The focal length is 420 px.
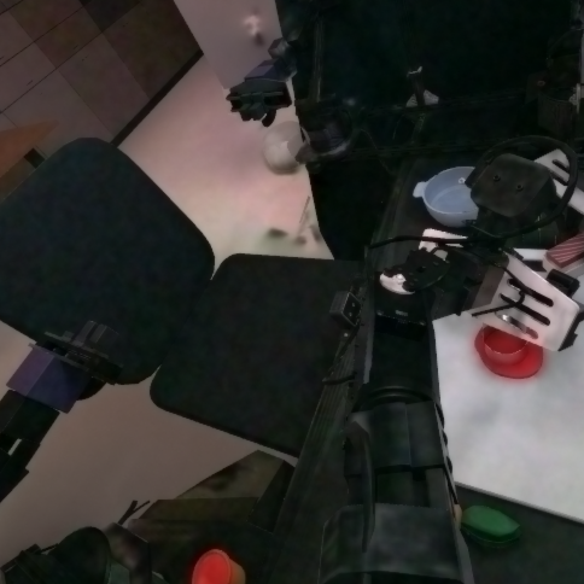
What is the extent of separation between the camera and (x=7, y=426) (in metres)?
0.450

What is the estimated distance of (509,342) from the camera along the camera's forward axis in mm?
574

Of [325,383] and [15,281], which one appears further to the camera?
[15,281]

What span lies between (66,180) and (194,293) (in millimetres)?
413

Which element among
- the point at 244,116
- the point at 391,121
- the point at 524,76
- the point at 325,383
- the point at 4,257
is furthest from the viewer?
the point at 391,121

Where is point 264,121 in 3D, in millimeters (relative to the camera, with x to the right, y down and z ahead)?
(-51, -333, 771)

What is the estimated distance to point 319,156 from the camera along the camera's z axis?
0.990 m

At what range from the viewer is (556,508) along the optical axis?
471 millimetres

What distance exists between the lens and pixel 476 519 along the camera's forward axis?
1.570 ft

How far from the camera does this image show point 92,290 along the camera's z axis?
3.005 ft

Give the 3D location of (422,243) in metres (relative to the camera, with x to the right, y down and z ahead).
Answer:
(0.131, -0.052, 0.410)

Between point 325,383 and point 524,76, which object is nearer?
point 325,383

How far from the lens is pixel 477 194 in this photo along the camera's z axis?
317mm

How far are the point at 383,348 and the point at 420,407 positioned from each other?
46mm

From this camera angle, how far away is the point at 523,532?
1.572 feet

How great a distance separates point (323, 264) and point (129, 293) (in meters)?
0.456

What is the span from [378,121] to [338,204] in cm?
38.3
